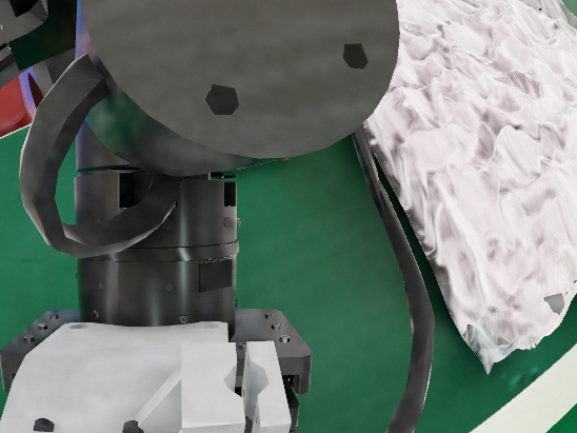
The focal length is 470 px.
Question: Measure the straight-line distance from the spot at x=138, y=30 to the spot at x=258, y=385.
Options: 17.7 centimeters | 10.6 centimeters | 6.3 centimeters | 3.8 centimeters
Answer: 6.3 centimeters

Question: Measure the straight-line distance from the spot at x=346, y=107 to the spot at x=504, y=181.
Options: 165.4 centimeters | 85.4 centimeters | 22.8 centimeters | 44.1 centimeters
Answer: 22.8 centimeters

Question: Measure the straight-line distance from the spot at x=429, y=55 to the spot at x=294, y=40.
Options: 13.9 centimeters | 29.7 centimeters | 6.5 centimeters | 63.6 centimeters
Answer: 29.7 centimeters

